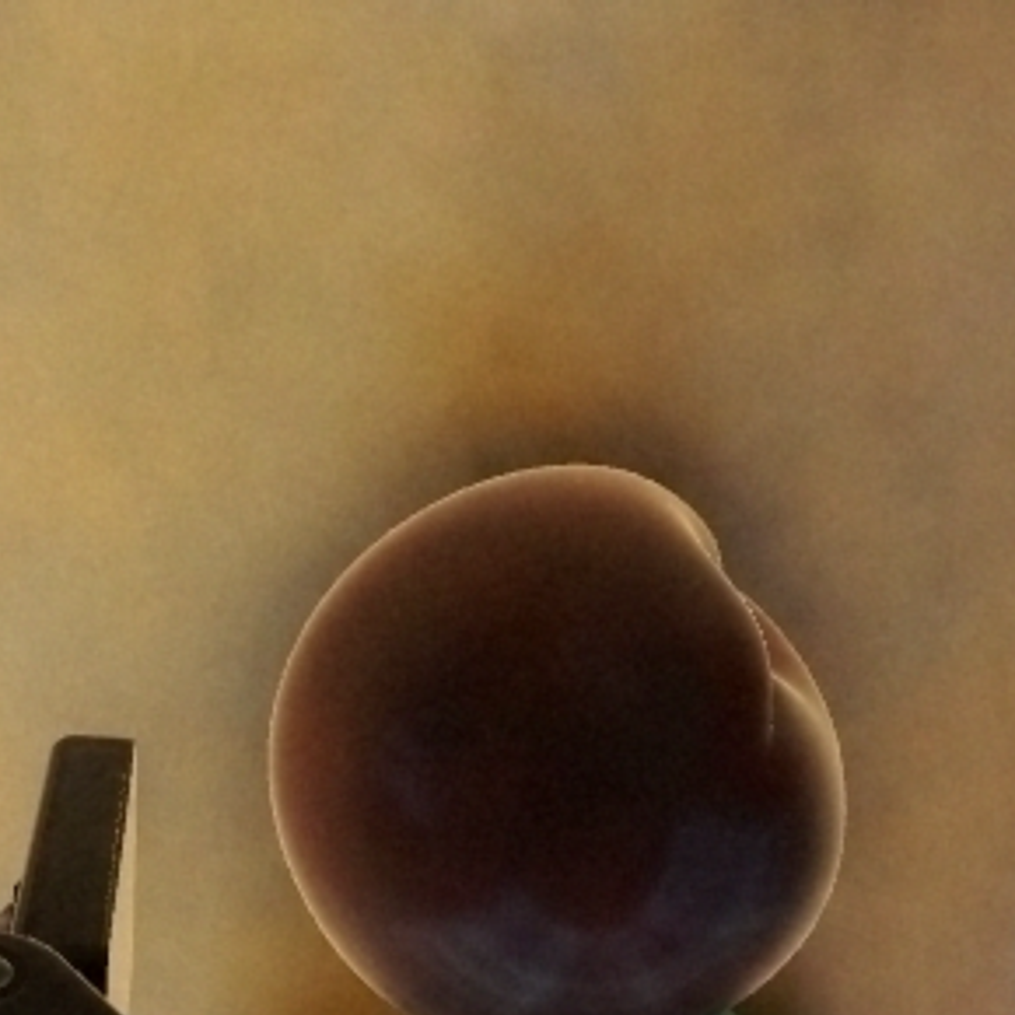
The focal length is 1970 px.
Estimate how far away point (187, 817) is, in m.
0.218
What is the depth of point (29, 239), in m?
0.196
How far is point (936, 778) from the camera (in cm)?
21.6
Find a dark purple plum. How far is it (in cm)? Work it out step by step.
Position in the image: (624, 736)
Edge pixels: (379, 539), (718, 1014)
Size in the image = sqrt((718 - 379)**2 + (1014 - 539)**2) = 584 px
Physical size ~ 5.0 cm
Distance from the camera = focal length * physical size / size in the image = 1970 * 5.0 / 584 = 16.9 cm
